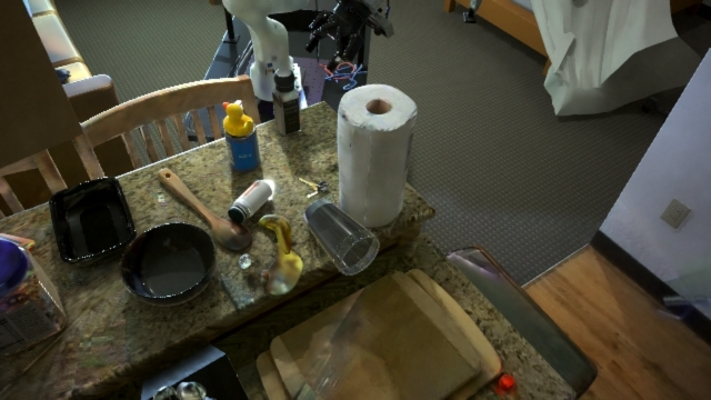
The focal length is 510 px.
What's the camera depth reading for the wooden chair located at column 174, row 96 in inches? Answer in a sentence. I'd estimate 52.5 in.
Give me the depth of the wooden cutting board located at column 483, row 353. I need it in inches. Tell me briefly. Maybe 41.2 in.
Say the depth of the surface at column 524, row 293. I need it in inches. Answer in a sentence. I'd say 55.2 in.
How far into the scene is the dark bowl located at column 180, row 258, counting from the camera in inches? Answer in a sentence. The dark bowl located at column 180, row 258 sits about 41.5 in away.
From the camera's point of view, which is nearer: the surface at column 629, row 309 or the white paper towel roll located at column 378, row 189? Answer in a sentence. Pretty sure it's the white paper towel roll located at column 378, row 189.
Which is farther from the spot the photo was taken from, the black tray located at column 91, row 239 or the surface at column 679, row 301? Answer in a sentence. The surface at column 679, row 301 is the farther one.
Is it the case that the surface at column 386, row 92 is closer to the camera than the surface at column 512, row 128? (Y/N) Y
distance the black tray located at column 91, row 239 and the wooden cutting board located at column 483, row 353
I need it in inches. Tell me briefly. Somewhere around 33.9 in.
